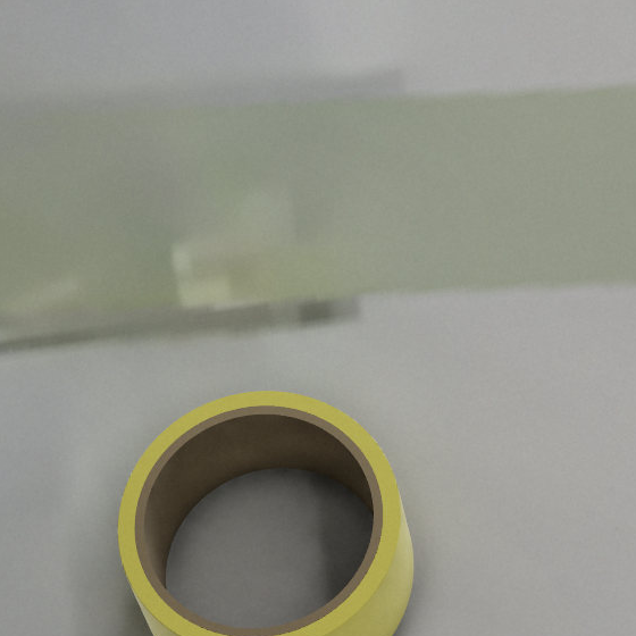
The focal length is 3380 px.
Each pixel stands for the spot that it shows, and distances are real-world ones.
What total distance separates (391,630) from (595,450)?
9.6 centimetres

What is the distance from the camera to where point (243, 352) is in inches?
46.68

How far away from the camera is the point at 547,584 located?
3.720ft

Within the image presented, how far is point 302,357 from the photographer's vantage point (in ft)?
3.879

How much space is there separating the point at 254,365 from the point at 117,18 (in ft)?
0.506

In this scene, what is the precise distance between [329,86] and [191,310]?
0.101m

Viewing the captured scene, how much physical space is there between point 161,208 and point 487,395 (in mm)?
141

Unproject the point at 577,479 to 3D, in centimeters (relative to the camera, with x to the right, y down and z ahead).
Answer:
(8.8, 5.5, 114.9)

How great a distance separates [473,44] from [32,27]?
16.5cm

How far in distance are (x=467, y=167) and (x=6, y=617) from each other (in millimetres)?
230

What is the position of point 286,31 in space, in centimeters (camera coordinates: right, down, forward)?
(-1.1, -10.5, 124.2)

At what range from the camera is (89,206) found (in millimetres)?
1219

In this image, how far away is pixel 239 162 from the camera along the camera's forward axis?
1.220m

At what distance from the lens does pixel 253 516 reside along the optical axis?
3.798ft

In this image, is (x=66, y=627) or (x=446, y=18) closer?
(x=66, y=627)

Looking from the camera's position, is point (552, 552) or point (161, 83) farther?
point (161, 83)

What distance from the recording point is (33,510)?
1.169 metres

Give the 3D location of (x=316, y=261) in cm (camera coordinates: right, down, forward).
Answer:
(-0.1, -2.0, 119.8)

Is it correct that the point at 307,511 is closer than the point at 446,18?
Yes

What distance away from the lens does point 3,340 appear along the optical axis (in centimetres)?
119.9

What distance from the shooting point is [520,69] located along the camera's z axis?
4.011ft
